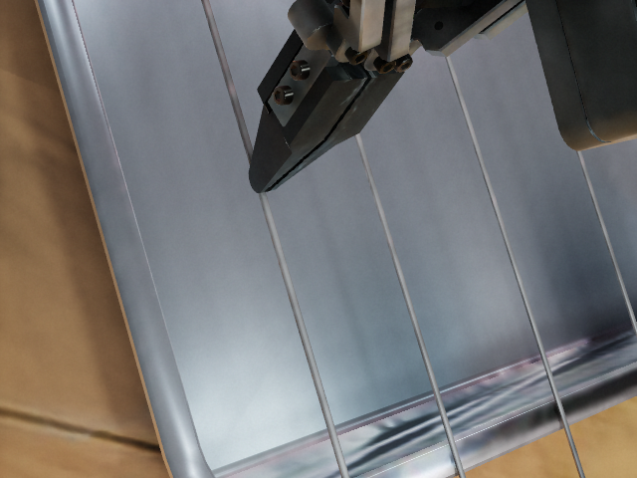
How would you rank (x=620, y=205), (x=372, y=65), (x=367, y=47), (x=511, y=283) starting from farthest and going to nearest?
(x=620, y=205), (x=511, y=283), (x=372, y=65), (x=367, y=47)

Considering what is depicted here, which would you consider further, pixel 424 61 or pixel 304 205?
pixel 424 61

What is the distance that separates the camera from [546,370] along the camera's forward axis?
42.3 centimetres

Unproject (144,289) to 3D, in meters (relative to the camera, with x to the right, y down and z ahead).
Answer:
(-0.052, 0.015, 0.330)

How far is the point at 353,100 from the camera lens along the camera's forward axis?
11.65 inches

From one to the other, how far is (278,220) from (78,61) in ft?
0.367

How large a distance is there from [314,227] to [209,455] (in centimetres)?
10.1

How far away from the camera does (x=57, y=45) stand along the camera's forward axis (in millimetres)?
333

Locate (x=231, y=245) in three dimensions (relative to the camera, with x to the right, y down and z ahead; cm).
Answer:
(-3.2, 0.2, 40.4)

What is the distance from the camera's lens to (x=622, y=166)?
0.560 metres

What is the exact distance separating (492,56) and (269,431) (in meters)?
0.224

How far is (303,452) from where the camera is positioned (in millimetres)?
396

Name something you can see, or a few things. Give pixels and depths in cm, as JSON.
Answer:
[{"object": "thin metal skewer", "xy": [329, 427], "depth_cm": 32.5}]

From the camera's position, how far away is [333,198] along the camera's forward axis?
439 mm

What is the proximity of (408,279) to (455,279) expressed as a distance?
0.027 metres

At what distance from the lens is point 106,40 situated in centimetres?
39.5

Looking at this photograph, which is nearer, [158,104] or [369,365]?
[158,104]

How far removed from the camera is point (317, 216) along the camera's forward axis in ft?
1.417
